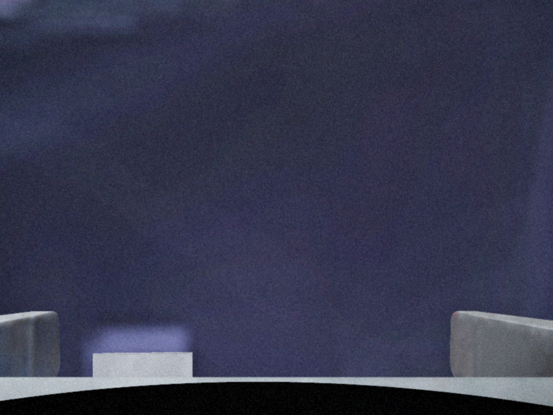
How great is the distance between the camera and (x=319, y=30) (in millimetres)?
155

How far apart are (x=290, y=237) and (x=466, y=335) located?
0.060 metres

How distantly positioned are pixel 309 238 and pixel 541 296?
0.060 metres

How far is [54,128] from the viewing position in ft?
0.505

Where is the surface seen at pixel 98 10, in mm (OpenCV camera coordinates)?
(-43, -48, 153)

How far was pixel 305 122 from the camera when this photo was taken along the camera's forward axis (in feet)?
0.513

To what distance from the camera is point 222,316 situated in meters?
0.159

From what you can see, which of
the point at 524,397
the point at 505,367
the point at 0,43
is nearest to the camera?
the point at 524,397

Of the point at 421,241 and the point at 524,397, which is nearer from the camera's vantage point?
the point at 524,397

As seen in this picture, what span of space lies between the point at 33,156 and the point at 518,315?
4.99 inches

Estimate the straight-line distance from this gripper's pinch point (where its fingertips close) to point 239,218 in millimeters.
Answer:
48

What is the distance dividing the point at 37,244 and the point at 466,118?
11.0 centimetres

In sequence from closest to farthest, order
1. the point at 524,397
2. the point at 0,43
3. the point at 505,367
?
the point at 524,397
the point at 505,367
the point at 0,43

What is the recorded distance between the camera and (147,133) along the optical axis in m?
0.155

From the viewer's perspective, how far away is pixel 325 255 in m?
0.159

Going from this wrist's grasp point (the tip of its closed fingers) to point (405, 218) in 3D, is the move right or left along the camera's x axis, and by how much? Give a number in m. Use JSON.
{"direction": "right", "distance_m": 0.036}

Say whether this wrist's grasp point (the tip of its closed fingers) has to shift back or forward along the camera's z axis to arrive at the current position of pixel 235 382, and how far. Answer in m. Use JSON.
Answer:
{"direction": "back", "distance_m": 0.097}

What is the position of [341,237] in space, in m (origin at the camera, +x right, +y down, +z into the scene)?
(0.016, 0.007, 0.159)

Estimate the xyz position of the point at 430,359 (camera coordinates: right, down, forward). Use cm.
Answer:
(3.9, 3.8, 16.2)

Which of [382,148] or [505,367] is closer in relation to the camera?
[505,367]

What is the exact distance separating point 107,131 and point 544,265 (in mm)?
113

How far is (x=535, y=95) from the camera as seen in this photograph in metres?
0.158

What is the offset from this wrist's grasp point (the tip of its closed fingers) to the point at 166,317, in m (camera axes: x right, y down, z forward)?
(-0.023, 0.003, 0.043)

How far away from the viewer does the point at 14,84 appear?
15.3 centimetres

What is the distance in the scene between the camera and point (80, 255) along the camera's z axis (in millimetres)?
156

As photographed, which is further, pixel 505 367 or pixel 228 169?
pixel 228 169

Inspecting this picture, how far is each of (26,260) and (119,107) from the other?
44 mm
